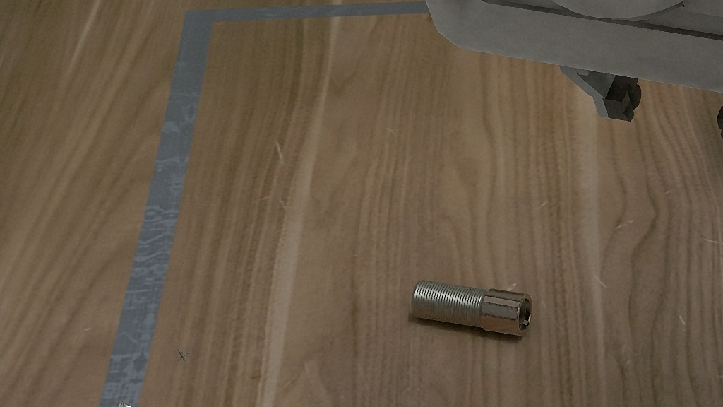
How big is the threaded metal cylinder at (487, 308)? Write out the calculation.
Real size ≈ 6.6 cm
Endpoints: (411, 297), (531, 315)
Size in the image = √((531 − 411)² + (315 − 297)²) = 121 px
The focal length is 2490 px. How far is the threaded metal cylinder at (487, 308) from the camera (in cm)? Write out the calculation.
Depth = focal length × real size / size in the image = 2490 × 6.6 / 121 = 135.8 cm
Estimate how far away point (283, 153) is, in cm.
154.8
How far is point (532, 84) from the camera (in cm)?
160.3
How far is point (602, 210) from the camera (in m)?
1.461
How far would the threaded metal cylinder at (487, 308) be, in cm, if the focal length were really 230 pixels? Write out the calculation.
Depth = focal length × real size / size in the image = 230 × 6.6 / 121 = 12.5 cm
